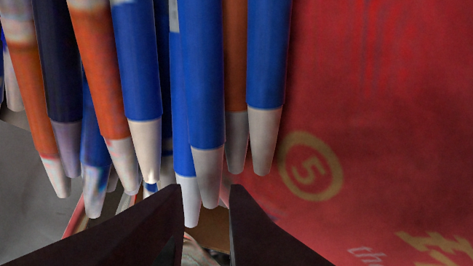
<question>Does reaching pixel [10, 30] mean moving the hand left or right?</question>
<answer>left</answer>
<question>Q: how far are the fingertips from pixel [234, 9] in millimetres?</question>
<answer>49 millimetres</answer>
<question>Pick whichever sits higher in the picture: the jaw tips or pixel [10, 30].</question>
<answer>pixel [10, 30]</answer>
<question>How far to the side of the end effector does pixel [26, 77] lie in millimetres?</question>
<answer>left: 49 millimetres</answer>
